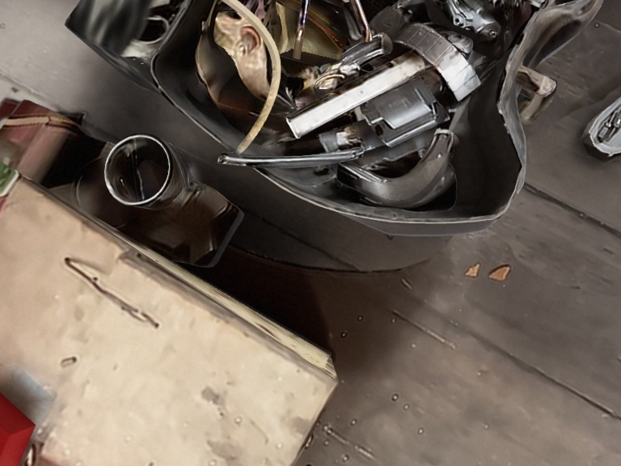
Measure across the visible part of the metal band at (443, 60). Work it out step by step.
Real span ≈ 9.8 cm
Endpoints: (404, 26), (474, 88)
Span in the image = √((474 - 404)² + (88 - 26)²) = 94 px
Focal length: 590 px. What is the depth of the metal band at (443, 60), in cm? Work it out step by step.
Distance = focal length × real span / span in the image = 590 × 9.8 / 94 = 61.5 cm
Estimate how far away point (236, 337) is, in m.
0.54
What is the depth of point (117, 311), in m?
0.56
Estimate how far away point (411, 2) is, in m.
0.61
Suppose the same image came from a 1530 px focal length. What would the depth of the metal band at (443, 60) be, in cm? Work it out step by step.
Distance = focal length × real span / span in the image = 1530 × 9.8 / 94 = 159.5 cm
